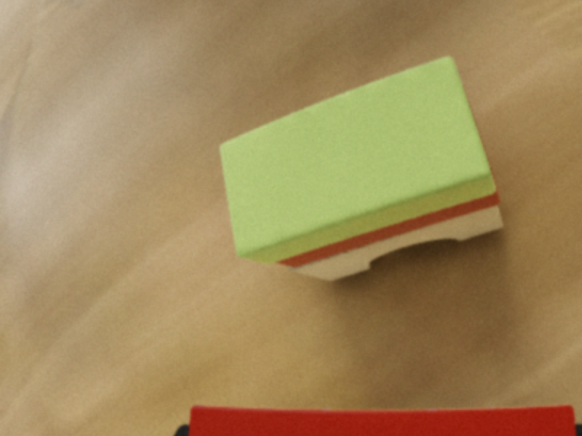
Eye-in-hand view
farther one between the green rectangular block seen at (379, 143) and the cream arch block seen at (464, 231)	cream arch block
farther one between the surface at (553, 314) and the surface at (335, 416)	surface at (553, 314)
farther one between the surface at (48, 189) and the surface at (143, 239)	surface at (48, 189)
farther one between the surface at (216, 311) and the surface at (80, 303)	surface at (80, 303)
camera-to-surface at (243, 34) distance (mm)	216
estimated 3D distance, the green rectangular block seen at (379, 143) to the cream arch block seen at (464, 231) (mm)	52
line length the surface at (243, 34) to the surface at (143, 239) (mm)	96
